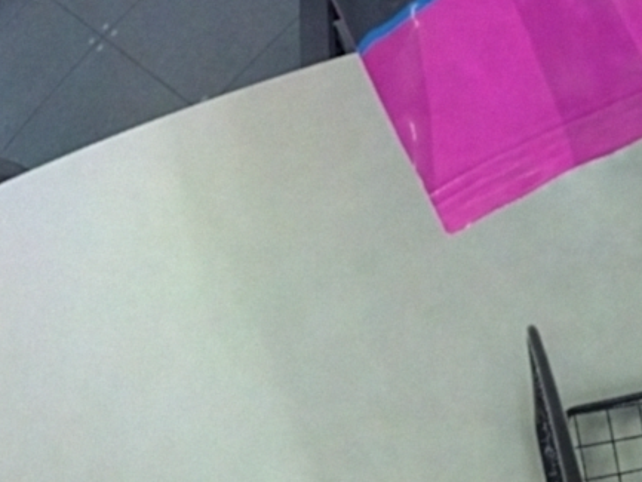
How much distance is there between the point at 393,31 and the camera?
127 millimetres

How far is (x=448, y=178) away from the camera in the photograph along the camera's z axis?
11.8cm

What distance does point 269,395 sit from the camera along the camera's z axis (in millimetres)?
266

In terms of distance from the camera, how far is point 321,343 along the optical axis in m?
0.267

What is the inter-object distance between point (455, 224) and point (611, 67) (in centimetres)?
4.3

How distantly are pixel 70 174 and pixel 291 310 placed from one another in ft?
0.575

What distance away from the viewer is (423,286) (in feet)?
0.858

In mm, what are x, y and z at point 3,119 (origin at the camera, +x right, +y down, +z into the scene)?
(-930, -360, 1683)

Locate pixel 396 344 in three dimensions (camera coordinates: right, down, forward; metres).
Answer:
(0.031, 0.042, 0.256)

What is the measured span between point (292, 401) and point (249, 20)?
1.364 m

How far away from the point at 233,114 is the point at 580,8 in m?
0.244

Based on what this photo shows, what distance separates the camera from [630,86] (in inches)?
4.24

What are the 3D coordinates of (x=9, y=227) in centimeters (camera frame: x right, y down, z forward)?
(-19.4, -1.0, 36.4)

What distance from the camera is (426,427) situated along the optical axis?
0.239m

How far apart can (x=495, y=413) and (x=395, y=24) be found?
0.162m

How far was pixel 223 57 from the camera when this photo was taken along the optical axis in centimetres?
145.2

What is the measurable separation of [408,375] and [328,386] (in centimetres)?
3.4

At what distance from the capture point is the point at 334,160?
30.0 centimetres
